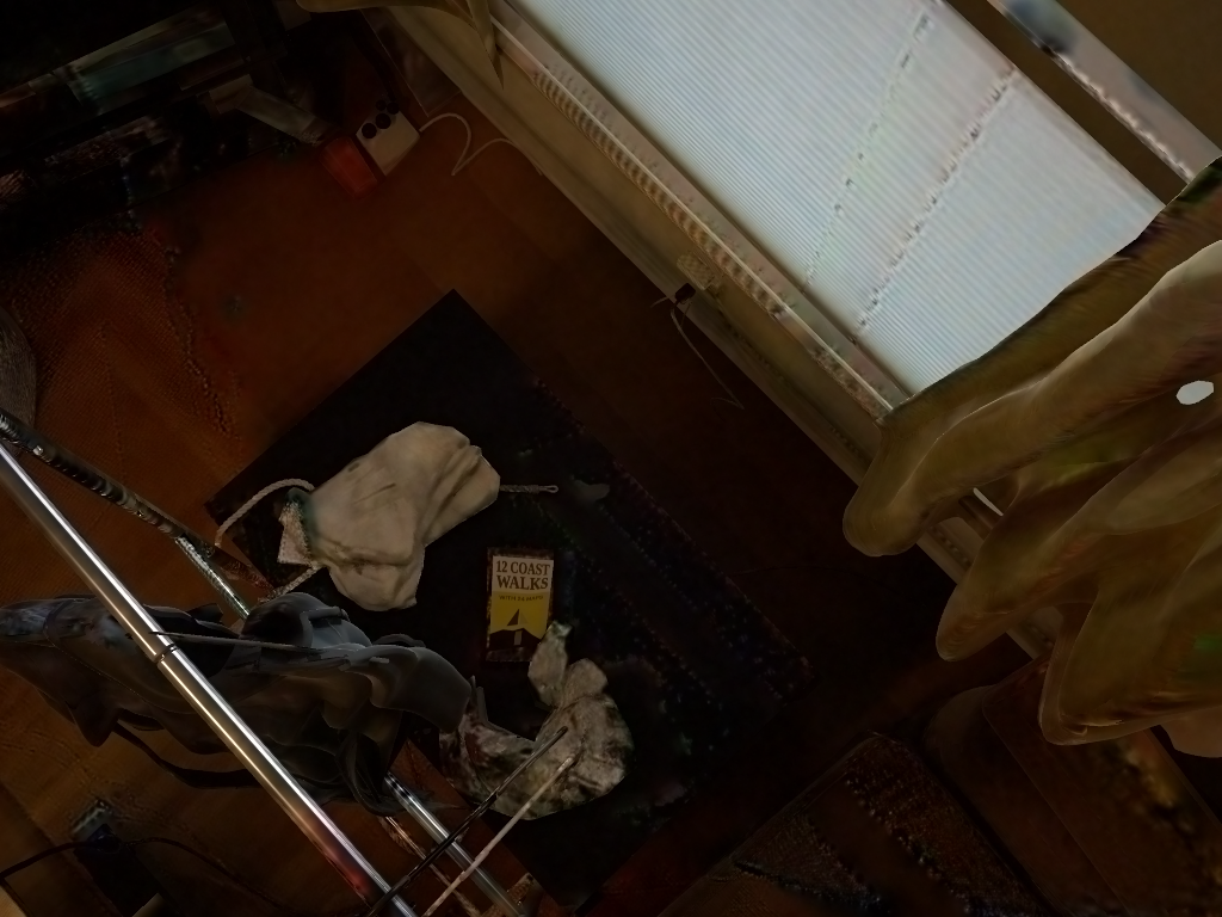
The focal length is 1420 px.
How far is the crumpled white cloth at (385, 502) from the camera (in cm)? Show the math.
Actual span ≈ 30.6 cm
Edge pixels: (330, 576), (444, 426)
Span in pixels = √((444 - 330)² + (576 - 426)²) = 188 px
Depth = focal length × actual span / span in pixels = 1420 × 30.6 / 188 = 231.1 cm
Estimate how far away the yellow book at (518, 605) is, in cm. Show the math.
Actual span ≈ 18.3 cm
Edge pixels: (518, 661), (520, 548)
Span in pixels = √((520 - 518)² + (661 - 548)²) = 113 px
Depth = focal length × actual span / span in pixels = 1420 × 18.3 / 113 = 230.0 cm
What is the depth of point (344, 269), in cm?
289.9
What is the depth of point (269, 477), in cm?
235.1
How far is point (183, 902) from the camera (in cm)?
264.3
